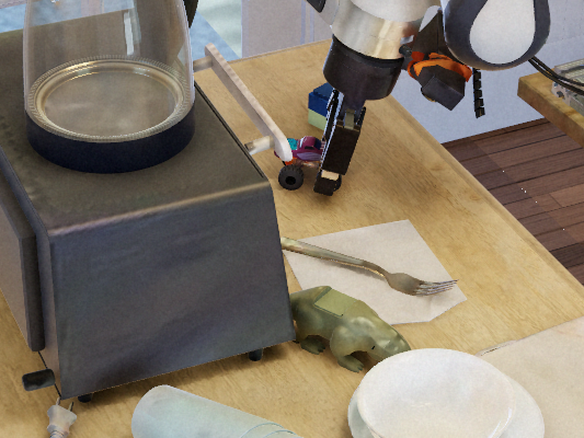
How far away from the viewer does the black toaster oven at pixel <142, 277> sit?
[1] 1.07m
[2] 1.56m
[2] 1.56m

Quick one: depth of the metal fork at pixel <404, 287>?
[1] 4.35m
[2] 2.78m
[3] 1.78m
[3] 1.78m

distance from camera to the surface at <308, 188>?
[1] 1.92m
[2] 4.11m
[1] 1.92m

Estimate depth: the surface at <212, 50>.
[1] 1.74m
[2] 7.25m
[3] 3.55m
[1] 1.74m

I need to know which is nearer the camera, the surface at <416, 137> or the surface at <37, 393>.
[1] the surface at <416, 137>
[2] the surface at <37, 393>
[2] the surface at <37, 393>

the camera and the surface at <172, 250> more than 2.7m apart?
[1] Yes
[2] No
[2] No

